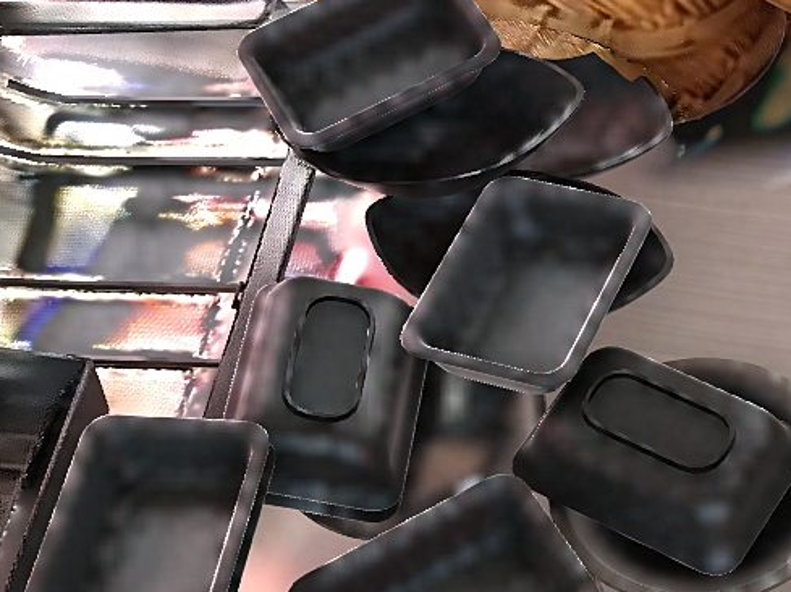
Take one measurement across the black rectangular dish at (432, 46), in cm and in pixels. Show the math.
Actual size ≈ 9.2 cm
Opposite edges: (265, 104), (475, 3)
Size in the image = √((475 − 265)² + (104 − 3)²) = 233 px
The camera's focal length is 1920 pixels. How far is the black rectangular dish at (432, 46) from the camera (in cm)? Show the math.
Depth = focal length × actual size ÷ size in the image = 1920 × 9.2 ÷ 233 = 75.8 cm
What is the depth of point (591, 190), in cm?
76.3
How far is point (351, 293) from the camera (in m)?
0.706
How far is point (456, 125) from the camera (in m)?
0.786
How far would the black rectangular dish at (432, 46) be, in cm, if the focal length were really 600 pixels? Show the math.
Depth = focal length × actual size ÷ size in the image = 600 × 9.2 ÷ 233 = 23.7 cm
